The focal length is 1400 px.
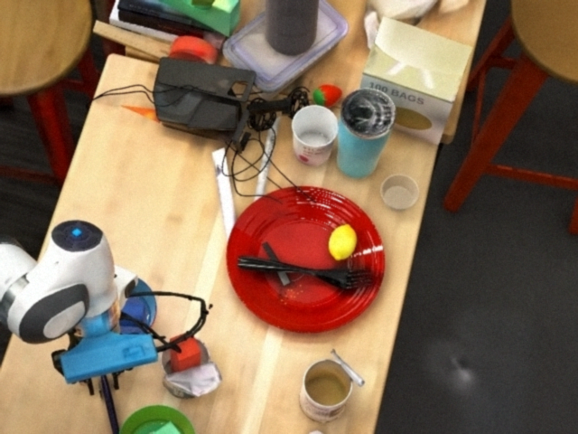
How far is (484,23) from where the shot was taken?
369.3cm

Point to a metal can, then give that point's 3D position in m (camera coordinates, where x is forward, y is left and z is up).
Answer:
(178, 386), at (2.108, 0.167, -0.255)

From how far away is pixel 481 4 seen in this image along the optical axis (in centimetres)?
254.2

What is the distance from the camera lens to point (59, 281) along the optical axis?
1.900 m

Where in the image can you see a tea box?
[427, 90]

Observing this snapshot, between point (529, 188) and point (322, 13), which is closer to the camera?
point (322, 13)

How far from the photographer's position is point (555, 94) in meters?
3.620

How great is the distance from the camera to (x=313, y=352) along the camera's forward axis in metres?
2.249

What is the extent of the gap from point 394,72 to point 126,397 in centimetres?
67.8

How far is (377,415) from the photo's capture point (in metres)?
2.214

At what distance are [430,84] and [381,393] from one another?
1.665 ft

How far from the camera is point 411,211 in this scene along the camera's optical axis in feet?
7.751

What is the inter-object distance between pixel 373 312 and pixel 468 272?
1.165 meters

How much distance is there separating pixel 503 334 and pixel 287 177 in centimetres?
115.8

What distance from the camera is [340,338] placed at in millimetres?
2262

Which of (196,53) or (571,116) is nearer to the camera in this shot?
(196,53)

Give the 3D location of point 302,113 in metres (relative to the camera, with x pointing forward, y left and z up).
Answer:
(2.343, -0.023, 0.173)

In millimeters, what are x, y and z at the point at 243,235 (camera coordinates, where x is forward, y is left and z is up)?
(2308, 75, -31)

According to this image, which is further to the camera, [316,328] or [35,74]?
[35,74]

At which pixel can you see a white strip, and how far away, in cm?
[229,218], 232.4 cm
